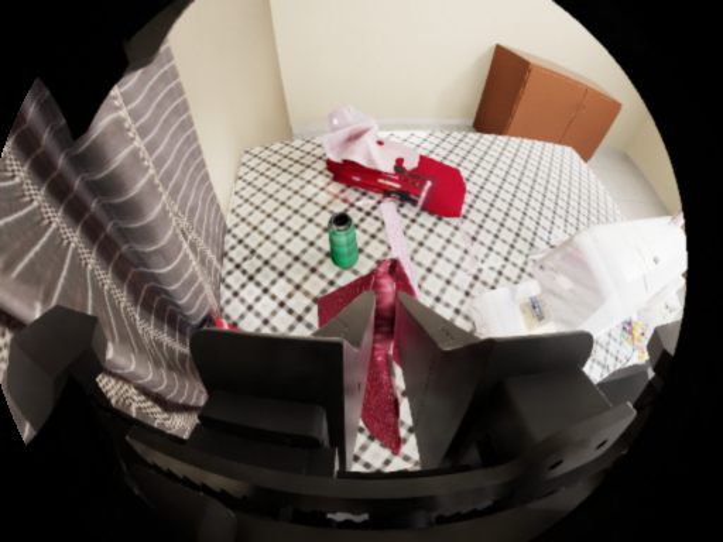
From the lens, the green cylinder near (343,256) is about 16.6 in away.
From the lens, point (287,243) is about 19.3 in away.
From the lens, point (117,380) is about 5.9 in away.
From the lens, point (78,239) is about 5.3 in away.
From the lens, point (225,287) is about 17.5 in away.
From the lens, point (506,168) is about 24.4 in away.
